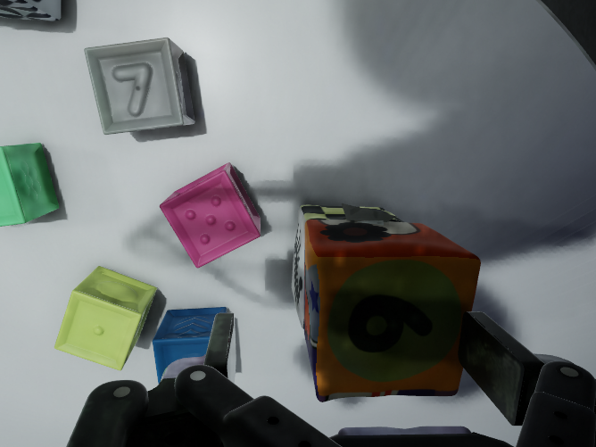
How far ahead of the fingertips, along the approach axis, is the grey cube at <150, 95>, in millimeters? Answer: 135 millimeters
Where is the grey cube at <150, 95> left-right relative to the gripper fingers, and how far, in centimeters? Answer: 10 centimeters to the left
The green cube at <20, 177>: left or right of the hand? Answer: Left
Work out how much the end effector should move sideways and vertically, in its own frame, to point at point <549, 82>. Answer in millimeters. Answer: 191 millimeters to the right, then 106 millimeters up
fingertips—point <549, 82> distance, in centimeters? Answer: 28 centimeters
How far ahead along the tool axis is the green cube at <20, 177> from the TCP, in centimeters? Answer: 15 centimeters
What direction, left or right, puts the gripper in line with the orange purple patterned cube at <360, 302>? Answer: Right
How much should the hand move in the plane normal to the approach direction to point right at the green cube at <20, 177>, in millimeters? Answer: 203 millimeters to the left, then 39 millimeters up
